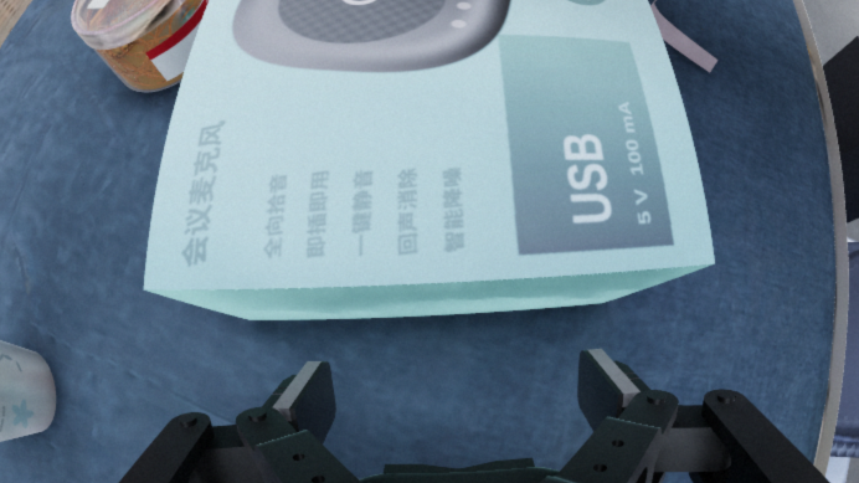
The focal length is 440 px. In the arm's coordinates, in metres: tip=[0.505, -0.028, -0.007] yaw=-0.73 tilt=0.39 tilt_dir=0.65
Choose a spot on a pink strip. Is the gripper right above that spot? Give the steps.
Pink strip: pixel (687, 47)
Spot straight below the gripper: (447, 372)
Gap right in the picture ≈ 0.173 m
Gap up in the picture ≈ 0.196 m
Picture right, in the arm's axes = (cos(yaw), sin(yaw)) = (cos(-0.73), sin(-0.73)) = (0.745, -0.667)
Picture up, in the arm's axes = (-sin(yaw), cos(yaw)) = (0.667, 0.745)
Move = gap right × picture right + gap up × picture up = 0.173 × (0.745, -0.667) + 0.196 × (0.667, 0.745) = (0.260, 0.031) m
Goal = tip + move = (0.505, -0.028) + (0.260, 0.031) = (0.765, 0.003) m
Distance to move = √(0.260² + 0.031²) = 0.262 m
Lined up (within 0.02 m)? 0.262 ≥ 0.02, so no
